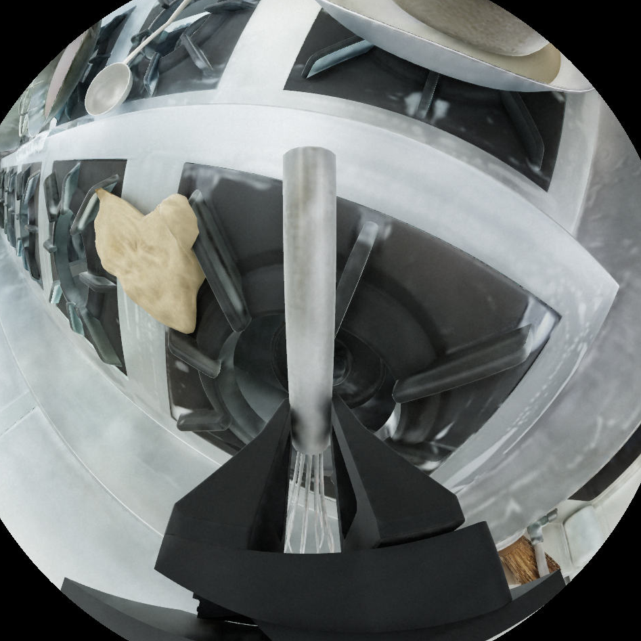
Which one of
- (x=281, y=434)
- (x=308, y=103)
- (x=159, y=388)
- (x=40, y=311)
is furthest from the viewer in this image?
(x=40, y=311)

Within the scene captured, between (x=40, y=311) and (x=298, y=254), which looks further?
(x=40, y=311)

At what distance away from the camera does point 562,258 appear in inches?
4.32

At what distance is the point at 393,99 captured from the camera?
0.577 ft

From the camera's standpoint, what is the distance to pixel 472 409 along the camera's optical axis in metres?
0.168

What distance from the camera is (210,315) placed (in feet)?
0.615

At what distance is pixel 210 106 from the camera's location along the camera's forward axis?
0.131 metres

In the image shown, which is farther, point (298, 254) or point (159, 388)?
point (159, 388)

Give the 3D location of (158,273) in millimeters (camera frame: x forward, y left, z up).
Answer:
(171, 129, 38)

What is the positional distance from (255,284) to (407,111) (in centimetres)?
22.2

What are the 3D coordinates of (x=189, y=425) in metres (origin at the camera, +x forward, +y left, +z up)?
(0.232, 0.140, -0.114)

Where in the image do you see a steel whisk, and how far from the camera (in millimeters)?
[308, 248], 77 millimeters

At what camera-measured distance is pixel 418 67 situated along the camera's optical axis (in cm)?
14.5

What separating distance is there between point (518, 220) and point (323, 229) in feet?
0.427

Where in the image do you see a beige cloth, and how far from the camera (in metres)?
[169, 269], 0.164 metres

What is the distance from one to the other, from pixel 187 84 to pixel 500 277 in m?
0.422

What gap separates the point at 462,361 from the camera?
0.467 ft

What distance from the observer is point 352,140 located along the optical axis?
12.4 cm

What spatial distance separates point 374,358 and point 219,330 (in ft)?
0.480
